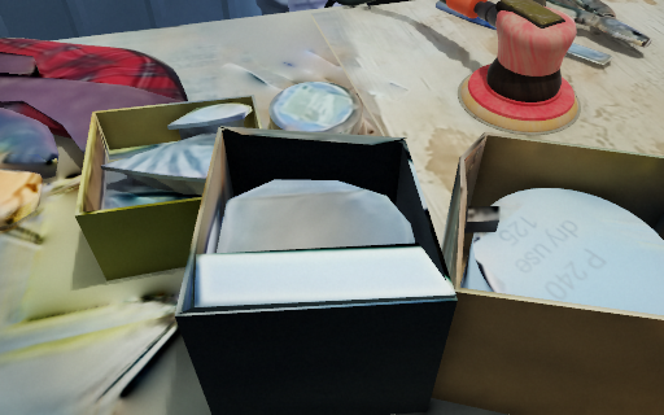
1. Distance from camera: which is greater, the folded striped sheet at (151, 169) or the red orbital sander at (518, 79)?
the red orbital sander
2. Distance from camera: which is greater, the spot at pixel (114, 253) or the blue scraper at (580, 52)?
the blue scraper at (580, 52)
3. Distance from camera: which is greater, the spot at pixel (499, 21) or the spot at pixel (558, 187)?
the spot at pixel (499, 21)
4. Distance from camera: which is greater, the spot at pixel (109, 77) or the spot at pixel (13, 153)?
the spot at pixel (109, 77)
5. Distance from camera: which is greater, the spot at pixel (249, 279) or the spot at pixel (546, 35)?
the spot at pixel (546, 35)
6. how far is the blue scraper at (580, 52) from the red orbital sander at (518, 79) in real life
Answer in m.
0.155 m
